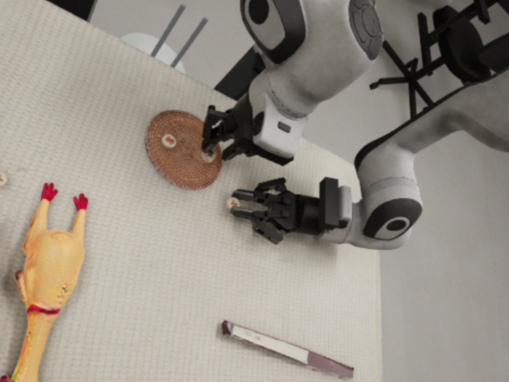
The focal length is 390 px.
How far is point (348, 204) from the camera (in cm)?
67.8
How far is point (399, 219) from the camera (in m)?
0.66
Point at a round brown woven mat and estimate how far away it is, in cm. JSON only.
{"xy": [187, 165], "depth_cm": 71.7}
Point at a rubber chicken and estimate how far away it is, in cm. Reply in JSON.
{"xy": [50, 250], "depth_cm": 49.9}
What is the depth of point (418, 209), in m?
0.66
